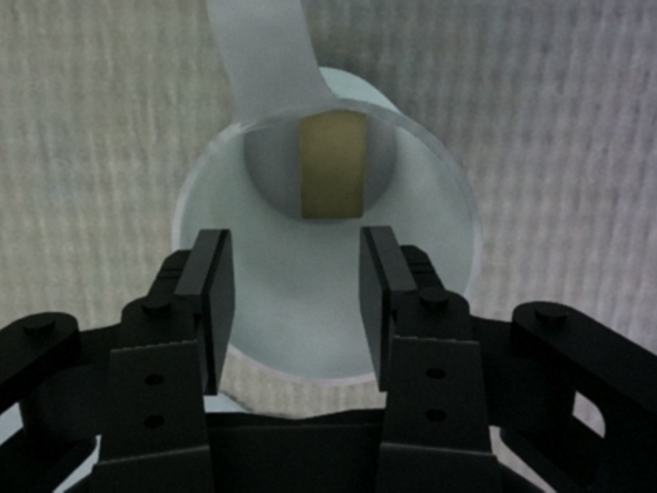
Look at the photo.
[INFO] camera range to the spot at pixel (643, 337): 308 mm
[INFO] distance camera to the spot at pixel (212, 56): 257 mm
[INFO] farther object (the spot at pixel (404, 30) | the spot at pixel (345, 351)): The spot at pixel (404, 30)
